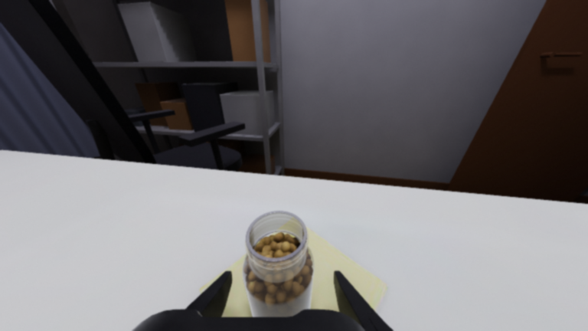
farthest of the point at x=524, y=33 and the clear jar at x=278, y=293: point at x=524, y=33
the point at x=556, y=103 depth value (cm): 106
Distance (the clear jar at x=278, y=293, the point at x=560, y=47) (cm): 186
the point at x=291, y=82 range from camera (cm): 129
